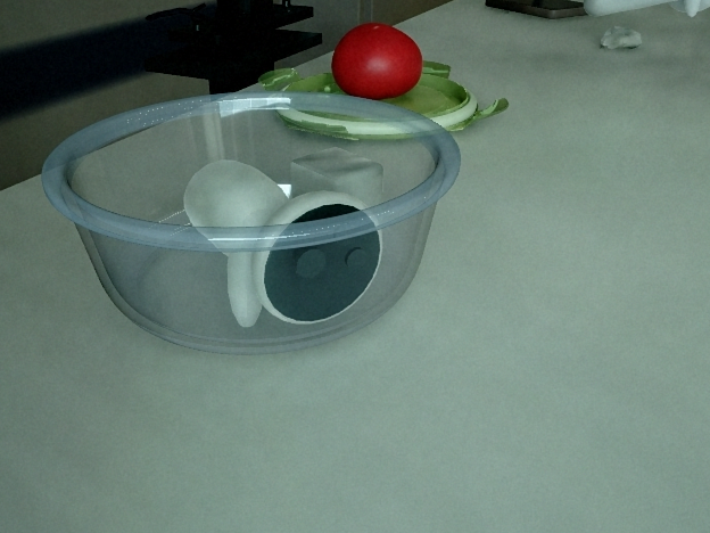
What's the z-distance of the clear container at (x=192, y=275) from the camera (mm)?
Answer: The camera is 218 millimetres from the clear container at (x=192, y=275).
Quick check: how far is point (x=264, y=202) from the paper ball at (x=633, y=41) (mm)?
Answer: Somewhere around 630 millimetres.
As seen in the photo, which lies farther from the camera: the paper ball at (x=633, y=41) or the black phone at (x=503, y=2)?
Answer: The black phone is further away.
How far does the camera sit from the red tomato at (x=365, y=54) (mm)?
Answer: Somewhere near 496 millimetres.
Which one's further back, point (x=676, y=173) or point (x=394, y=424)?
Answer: That's point (x=676, y=173).
